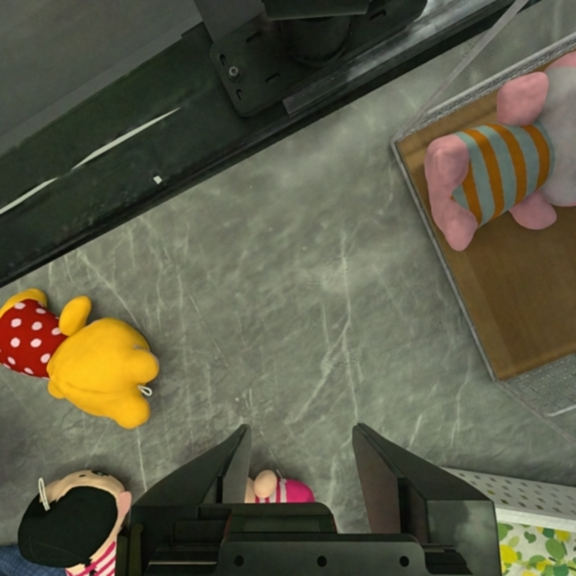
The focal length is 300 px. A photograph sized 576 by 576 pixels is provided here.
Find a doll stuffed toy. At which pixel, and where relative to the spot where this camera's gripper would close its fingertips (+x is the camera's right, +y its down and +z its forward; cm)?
(81, 514), offset (-24.3, 16.6, 17.7)

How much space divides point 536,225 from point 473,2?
9.02 inches

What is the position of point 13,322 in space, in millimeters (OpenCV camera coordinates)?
(-293, 37, 325)

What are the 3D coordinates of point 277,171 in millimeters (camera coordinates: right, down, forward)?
(-12, -130, 339)

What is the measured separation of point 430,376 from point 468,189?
22.0 cm

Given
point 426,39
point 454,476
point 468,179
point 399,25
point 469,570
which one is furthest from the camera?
point 426,39

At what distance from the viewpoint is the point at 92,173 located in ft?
1.160

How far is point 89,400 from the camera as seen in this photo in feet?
1.018

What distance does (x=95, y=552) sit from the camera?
0.363 m

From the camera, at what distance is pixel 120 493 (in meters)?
0.377

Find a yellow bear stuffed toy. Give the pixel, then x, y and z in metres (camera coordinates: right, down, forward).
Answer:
(67,356), at (-0.227, 0.071, 0.312)

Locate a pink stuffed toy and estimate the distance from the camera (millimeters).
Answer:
[470,178], 255 millimeters

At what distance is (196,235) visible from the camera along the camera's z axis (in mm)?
358

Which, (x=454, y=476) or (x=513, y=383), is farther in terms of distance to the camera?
(x=513, y=383)

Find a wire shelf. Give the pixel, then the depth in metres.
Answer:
[476,50], 0.161 metres

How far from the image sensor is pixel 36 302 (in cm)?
35.2

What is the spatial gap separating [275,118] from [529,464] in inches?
20.17

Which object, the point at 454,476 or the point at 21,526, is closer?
the point at 454,476

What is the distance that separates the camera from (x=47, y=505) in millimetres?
354

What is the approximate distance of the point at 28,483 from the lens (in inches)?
17.17

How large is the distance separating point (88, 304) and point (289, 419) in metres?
0.280
